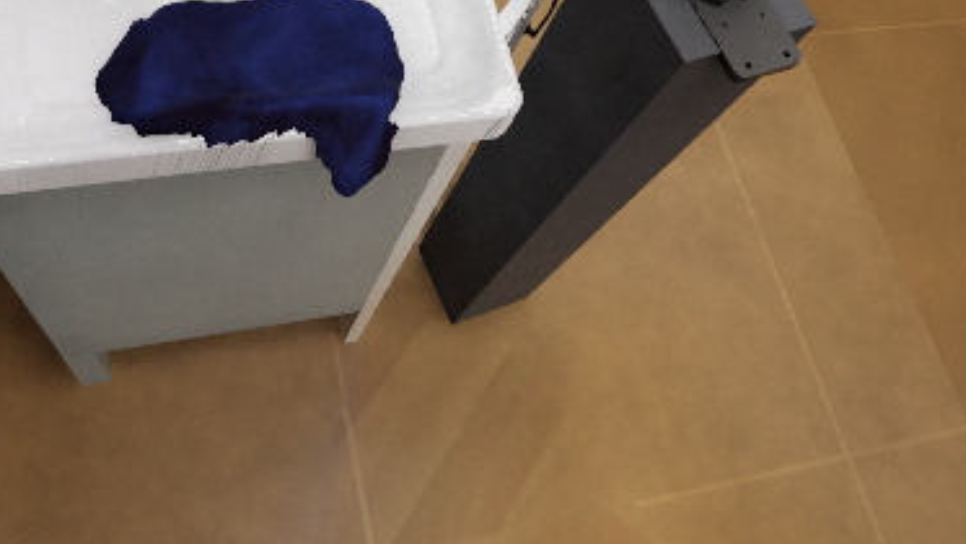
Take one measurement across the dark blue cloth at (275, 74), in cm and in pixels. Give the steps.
True span ≈ 21.1 cm
Endpoints: (127, 31), (393, 109)
Apparent span = √((393 - 127)² + (109 - 31)²) = 277 px
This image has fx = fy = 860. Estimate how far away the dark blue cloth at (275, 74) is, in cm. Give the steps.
Distance = focal length × true span / apparent span = 860 × 21.1 / 277 = 65.5 cm
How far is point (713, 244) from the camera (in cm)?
152.9
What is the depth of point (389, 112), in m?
0.629
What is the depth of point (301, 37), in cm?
66.6
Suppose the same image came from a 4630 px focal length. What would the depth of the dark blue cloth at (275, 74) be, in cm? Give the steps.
Distance = focal length × true span / apparent span = 4630 × 21.1 / 277 = 352.7 cm
